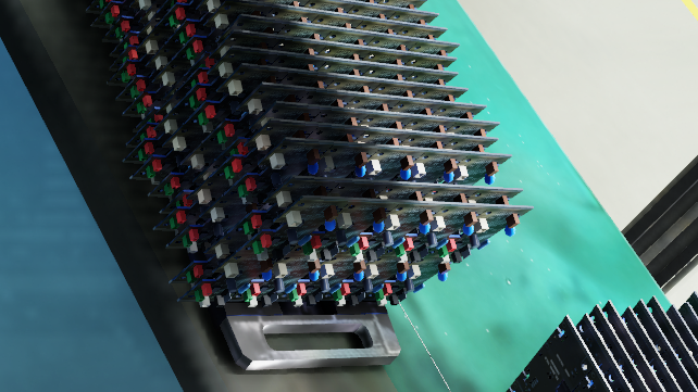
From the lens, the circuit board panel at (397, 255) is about 1014 millimeters away.
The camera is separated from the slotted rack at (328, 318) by 1076 millimeters.
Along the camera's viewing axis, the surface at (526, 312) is 1235 millimeters out.
